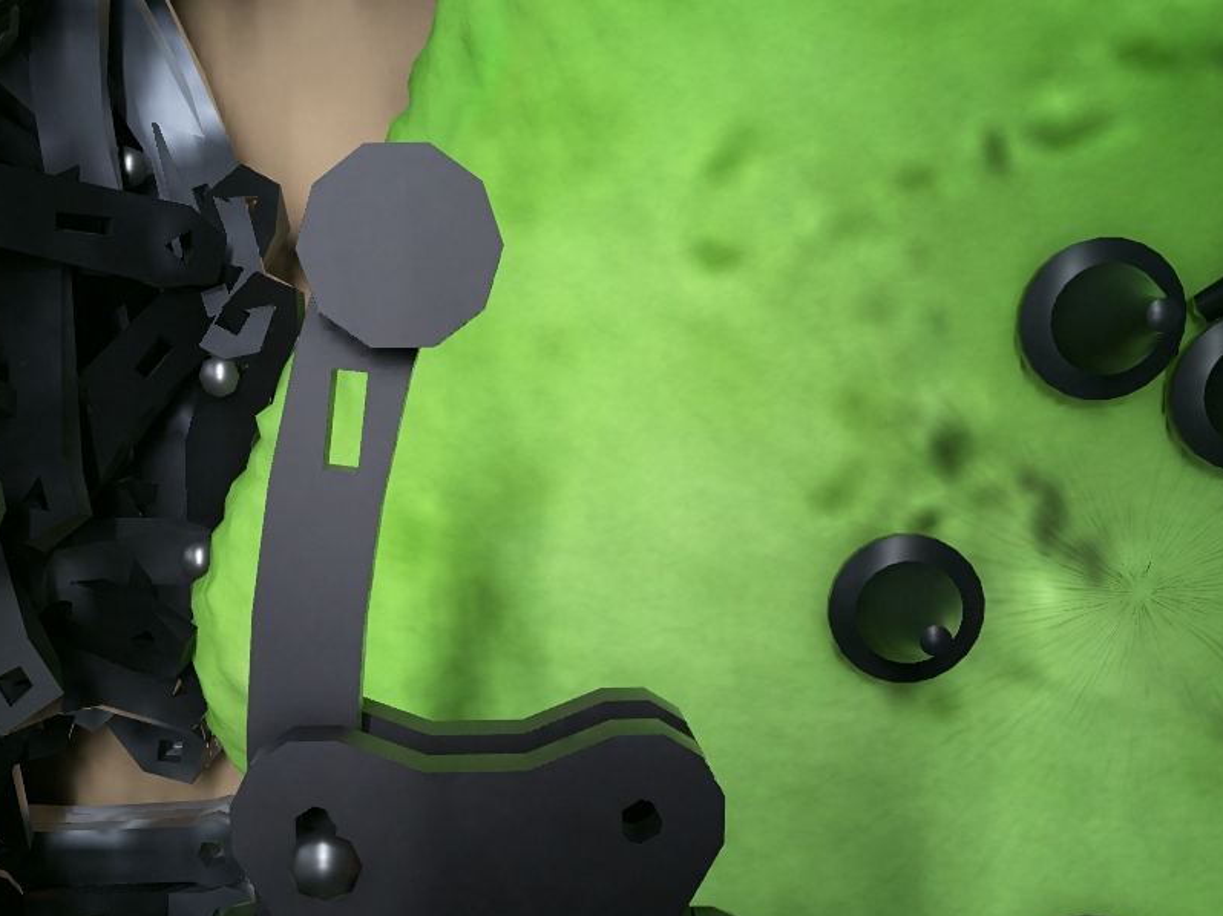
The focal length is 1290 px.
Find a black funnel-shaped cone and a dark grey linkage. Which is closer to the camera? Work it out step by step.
Black funnel-shaped cone: pixel (917, 592), depth ≈ 12.7 cm
Dark grey linkage: pixel (547, 907), depth ≈ 7.6 cm
Compare the depths: 7.6 < 12.7
Answer: dark grey linkage
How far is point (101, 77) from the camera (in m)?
0.14
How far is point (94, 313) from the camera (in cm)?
15.7
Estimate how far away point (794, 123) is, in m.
0.13
